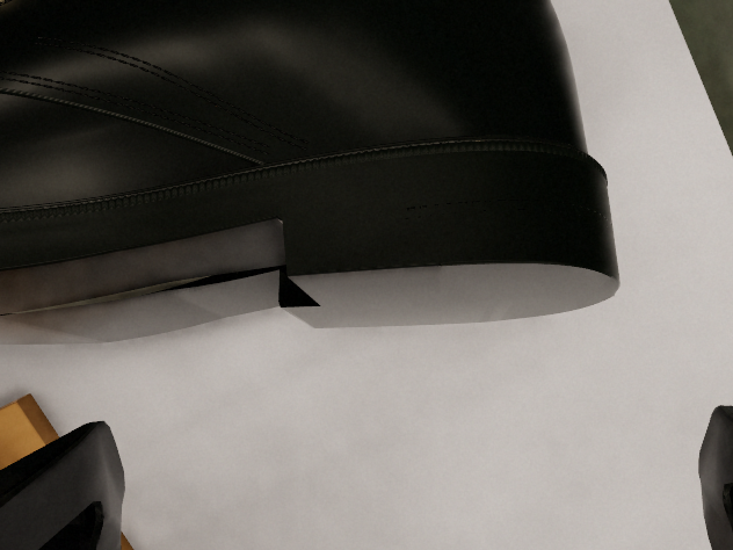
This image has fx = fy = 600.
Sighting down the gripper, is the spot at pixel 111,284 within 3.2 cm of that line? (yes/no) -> no
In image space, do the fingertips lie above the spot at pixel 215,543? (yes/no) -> yes
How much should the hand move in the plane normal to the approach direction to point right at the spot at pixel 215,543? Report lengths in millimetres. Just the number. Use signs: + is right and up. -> (-80, -145)
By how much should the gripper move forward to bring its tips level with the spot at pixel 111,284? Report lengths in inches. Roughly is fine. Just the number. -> 3
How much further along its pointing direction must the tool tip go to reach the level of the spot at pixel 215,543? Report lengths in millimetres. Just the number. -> 100
